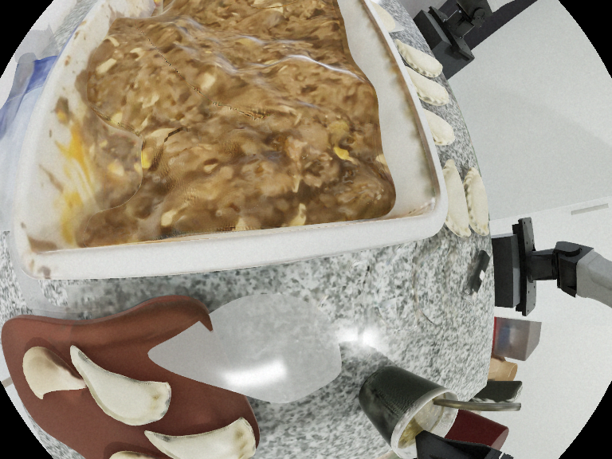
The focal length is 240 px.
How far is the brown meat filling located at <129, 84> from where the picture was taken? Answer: 13.1 cm.
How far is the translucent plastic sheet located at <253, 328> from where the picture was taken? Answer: 17.8 cm.
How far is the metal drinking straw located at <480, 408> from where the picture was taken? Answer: 11.4 cm.
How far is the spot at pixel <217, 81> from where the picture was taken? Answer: 15.7 cm.
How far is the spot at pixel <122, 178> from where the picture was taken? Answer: 16.1 cm.
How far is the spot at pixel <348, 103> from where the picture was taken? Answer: 17.9 cm.
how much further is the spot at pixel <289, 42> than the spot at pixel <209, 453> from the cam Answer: 8.0 cm.
